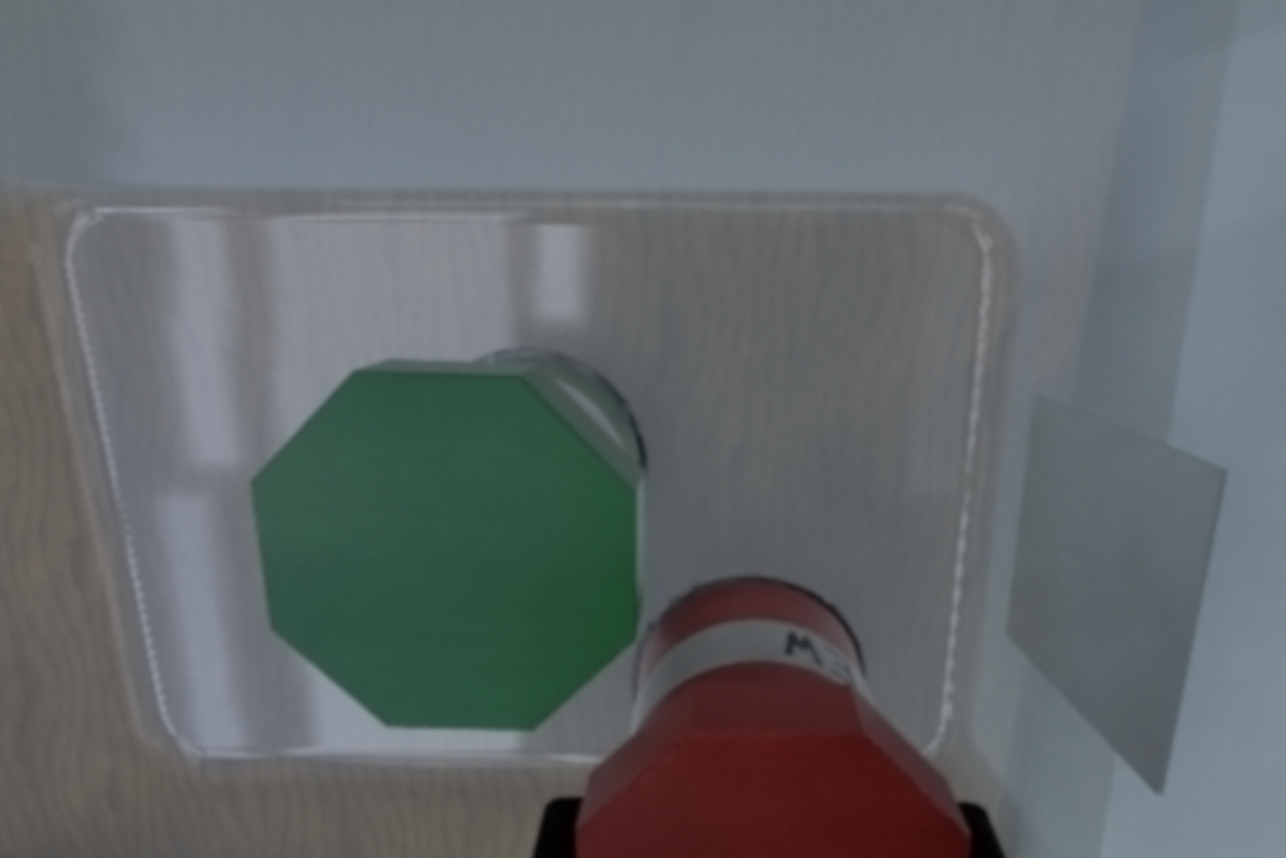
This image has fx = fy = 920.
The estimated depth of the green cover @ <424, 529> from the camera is 143 millimeters.
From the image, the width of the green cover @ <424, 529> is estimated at 60 millimeters.
